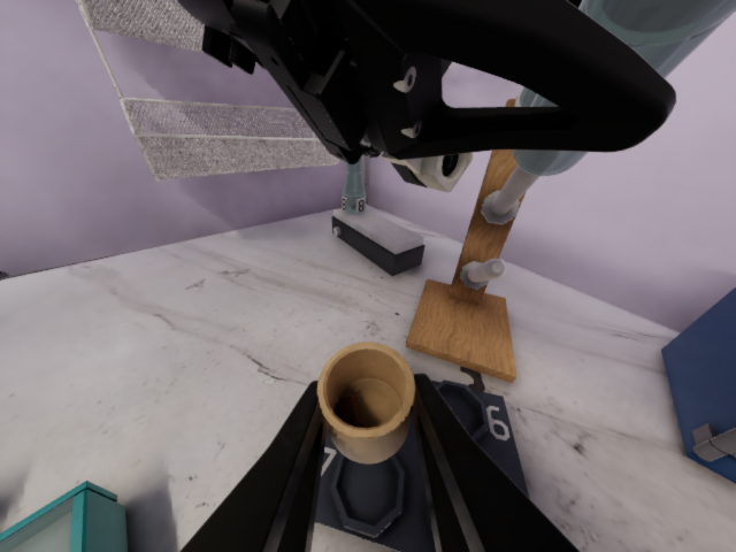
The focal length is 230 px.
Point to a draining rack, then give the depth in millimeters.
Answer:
(474,342), 254 millimeters

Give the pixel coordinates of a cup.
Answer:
[384,409]

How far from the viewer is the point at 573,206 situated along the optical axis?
0.36 m

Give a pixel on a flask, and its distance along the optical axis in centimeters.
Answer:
(358, 197), 43.1 centimeters

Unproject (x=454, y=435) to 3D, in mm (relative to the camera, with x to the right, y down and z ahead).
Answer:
(23, 43, 62)

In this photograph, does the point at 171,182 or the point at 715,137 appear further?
the point at 171,182

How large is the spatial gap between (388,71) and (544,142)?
0.170ft

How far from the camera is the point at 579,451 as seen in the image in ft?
0.61

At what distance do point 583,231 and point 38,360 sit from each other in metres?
0.70

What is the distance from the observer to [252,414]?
0.651 feet

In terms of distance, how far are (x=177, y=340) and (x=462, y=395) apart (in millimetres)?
303

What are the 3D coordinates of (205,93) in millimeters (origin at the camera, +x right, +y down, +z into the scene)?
(-297, -333, 419)

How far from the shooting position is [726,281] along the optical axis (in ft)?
0.91

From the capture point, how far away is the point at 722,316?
0.698 feet

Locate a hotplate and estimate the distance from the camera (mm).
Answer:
(390, 247), 359 mm

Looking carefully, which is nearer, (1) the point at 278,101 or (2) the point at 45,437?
(2) the point at 45,437

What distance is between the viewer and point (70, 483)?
0.16m

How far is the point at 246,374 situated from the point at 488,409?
222mm

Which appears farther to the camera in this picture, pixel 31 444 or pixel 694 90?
pixel 694 90

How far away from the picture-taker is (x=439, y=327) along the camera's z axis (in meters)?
0.27

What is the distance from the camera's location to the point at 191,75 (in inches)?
15.65
